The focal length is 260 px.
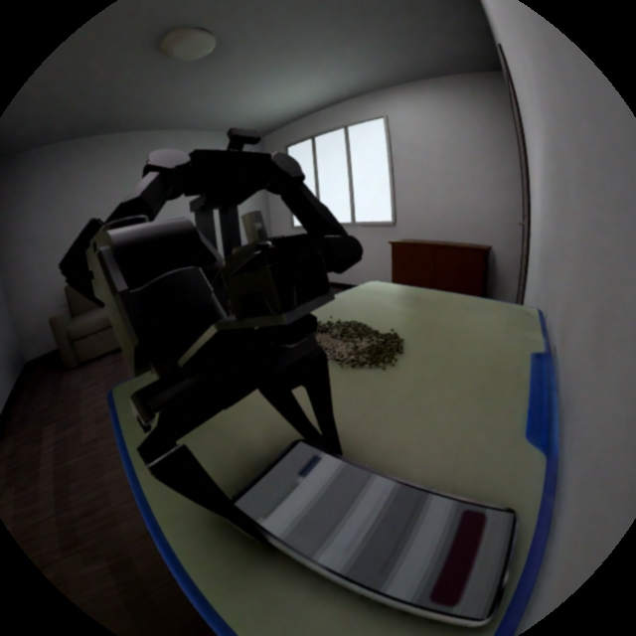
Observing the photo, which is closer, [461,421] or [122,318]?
[122,318]

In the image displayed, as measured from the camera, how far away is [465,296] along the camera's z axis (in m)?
0.524

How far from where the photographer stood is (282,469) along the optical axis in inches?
5.85

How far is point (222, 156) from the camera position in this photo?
0.588 m

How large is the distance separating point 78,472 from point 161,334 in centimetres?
161.2

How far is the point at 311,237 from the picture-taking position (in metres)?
0.079

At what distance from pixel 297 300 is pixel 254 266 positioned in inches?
0.61

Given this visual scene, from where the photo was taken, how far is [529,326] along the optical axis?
13.73 inches

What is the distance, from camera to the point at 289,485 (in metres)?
0.137

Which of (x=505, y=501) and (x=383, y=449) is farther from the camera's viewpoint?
(x=383, y=449)

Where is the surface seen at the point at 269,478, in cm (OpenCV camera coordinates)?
(-3.1, 10.2, 14.2)

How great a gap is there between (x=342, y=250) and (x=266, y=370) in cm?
65.6

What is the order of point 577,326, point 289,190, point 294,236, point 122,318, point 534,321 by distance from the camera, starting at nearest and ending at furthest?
1. point 294,236
2. point 122,318
3. point 577,326
4. point 534,321
5. point 289,190

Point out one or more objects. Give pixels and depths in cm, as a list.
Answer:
- striped gray slab (372, 546): 9.5 cm

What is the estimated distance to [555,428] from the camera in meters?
0.151

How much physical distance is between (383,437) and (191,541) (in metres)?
0.165

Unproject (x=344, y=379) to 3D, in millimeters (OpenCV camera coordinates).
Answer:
(29, 68, 280)

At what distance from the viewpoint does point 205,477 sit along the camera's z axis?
0.292 feet
